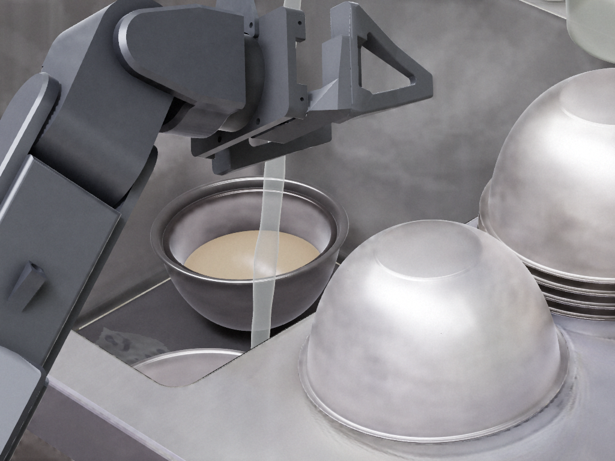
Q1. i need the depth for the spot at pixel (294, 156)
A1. Approximately 2.23 m

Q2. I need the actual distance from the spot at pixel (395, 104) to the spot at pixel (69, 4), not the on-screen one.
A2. Approximately 0.67 m

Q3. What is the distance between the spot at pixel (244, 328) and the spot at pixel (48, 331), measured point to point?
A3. Approximately 0.80 m

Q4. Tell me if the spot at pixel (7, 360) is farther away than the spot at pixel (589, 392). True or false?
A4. False

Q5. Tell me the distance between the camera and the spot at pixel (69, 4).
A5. Approximately 2.04 m

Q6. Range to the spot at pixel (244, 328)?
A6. Approximately 2.11 m

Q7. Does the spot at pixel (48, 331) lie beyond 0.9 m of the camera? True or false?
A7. True

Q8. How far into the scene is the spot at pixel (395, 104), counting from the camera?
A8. Approximately 1.42 m

